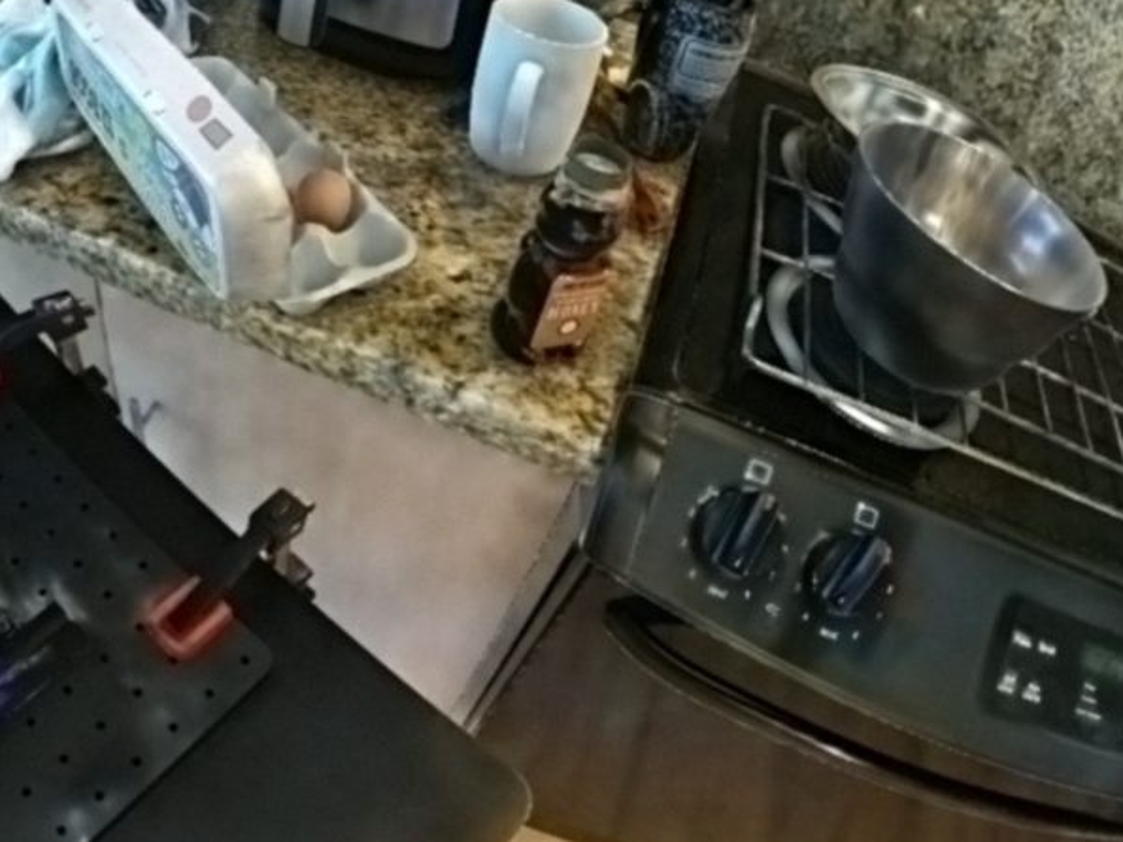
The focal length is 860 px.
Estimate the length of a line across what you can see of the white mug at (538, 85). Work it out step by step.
Real size ≈ 8.8 cm
Edges: (475, 70), (588, 98)
Size in pixels = sqrt((588 - 475)^2 + (98 - 70)^2) = 116 px
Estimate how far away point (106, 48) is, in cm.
46.8
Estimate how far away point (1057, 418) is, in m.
0.580
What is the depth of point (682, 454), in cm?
48.8
